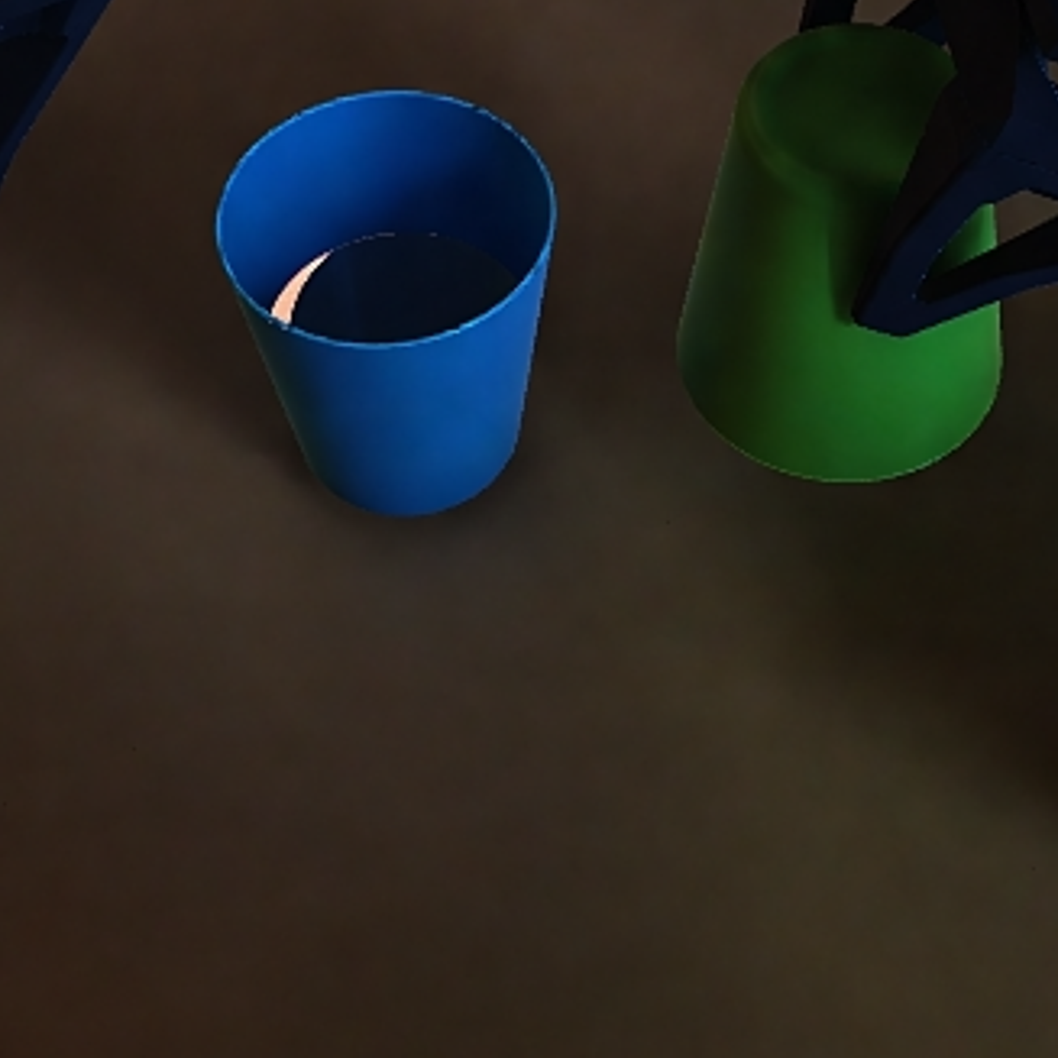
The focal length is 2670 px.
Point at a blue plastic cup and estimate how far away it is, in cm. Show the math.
Location: (409, 241)
Edges: (333, 100), (494, 475)
Size in the image = √((494 - 333)² + (475 - 100)²) = 408 px
Real size ≈ 10.0 cm
Distance from the camera = focal length · real size / size in the image = 2670 · 10.0 / 408 = 65.4 cm
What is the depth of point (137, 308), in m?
0.704
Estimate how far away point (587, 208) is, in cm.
73.1
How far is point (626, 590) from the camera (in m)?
0.649
